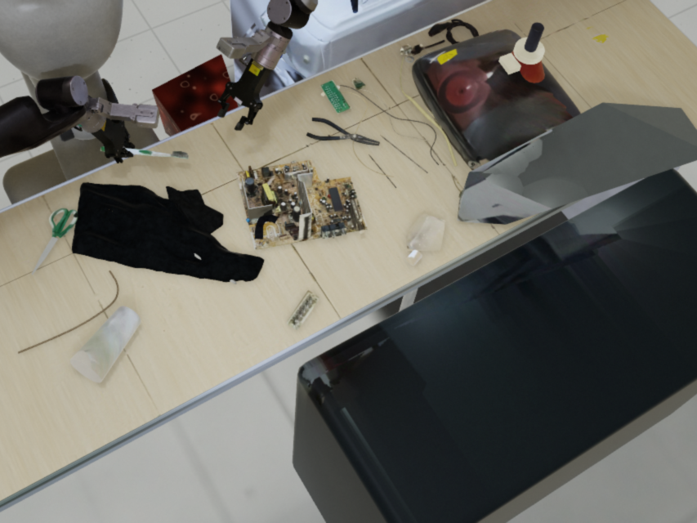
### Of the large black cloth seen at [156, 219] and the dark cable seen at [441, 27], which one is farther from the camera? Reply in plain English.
Looks like the dark cable.

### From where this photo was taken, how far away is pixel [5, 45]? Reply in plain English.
The camera is 1.63 m from pixel [5, 45].

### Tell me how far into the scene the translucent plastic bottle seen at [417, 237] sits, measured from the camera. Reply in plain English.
I'd estimate 1.88 m.

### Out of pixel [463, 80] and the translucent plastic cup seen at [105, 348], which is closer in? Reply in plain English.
That would be the translucent plastic cup seen at [105, 348].

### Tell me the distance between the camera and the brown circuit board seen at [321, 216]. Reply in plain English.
Roughly 1.91 m.

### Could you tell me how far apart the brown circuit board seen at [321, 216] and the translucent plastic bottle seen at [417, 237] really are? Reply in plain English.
0.22 m or so.

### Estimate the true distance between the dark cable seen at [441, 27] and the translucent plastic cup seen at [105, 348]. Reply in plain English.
About 1.17 m.

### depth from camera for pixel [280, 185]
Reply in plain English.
Roughly 1.94 m from the viewpoint.

